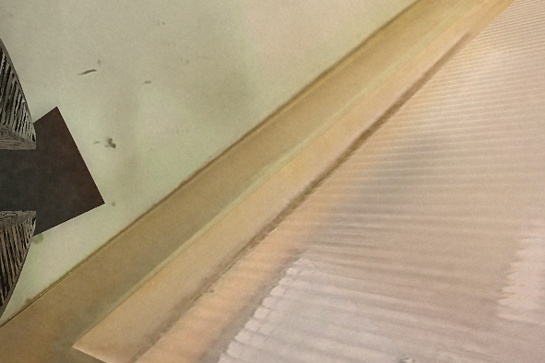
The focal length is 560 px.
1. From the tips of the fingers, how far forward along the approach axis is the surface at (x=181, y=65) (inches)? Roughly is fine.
Around 4 inches.
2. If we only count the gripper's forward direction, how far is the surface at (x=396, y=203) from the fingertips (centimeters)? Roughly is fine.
Around 4 centimeters.
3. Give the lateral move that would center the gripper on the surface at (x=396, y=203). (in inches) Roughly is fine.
Right: 5 inches.
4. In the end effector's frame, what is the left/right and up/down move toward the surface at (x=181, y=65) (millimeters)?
Right: 42 millimeters / up: 59 millimeters.
